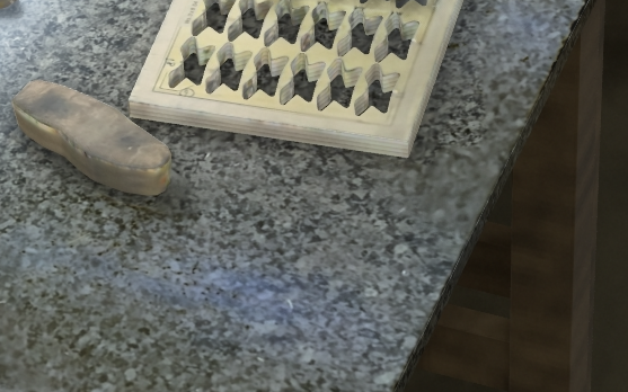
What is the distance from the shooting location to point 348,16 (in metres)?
2.45

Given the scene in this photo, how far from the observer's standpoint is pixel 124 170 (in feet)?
7.59

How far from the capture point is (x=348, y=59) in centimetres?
240.9

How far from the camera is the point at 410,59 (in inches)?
94.75

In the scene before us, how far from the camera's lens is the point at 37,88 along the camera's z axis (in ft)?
7.79

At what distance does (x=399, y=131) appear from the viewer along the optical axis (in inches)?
92.43

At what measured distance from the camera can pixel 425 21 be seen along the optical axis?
2438 millimetres

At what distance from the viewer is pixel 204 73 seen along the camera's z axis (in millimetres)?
2402

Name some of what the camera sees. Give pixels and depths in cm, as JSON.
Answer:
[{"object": "worn wooden block", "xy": [86, 142], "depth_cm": 233.0}]
